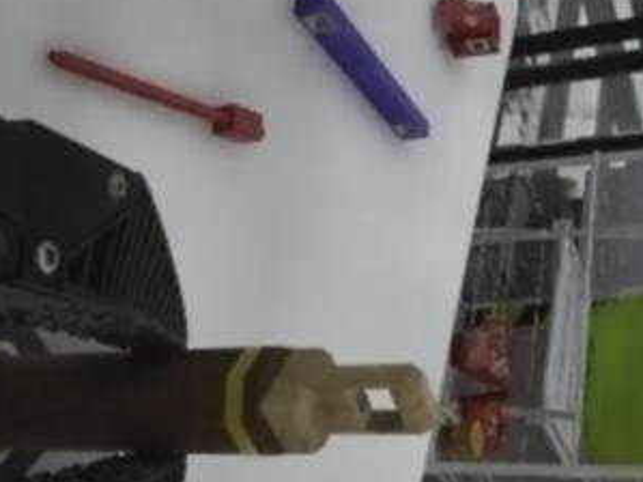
distance from camera to the red snack bag at [474, 347] (metres): 1.68
3D dist the green basket at [639, 347] to the brown cylindrical post at [224, 381] (metres): 1.49
the green basket at [639, 347] range from camera (metres): 1.53
